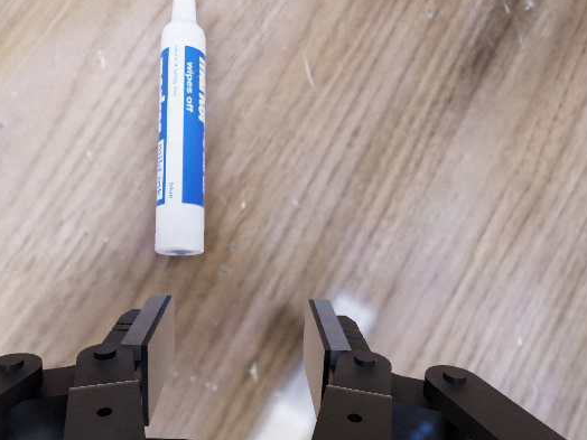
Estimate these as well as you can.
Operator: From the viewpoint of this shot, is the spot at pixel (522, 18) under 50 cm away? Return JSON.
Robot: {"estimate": true}
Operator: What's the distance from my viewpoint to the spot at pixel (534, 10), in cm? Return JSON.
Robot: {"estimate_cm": 23.4}
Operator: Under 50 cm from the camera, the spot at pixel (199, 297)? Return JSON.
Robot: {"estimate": true}
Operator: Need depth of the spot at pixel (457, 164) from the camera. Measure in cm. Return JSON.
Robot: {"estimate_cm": 21.4}
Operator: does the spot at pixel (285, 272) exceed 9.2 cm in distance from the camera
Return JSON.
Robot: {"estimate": true}
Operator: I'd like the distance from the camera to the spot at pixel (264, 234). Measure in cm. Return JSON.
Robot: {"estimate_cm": 19.9}
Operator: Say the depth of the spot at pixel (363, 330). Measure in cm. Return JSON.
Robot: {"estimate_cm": 19.5}
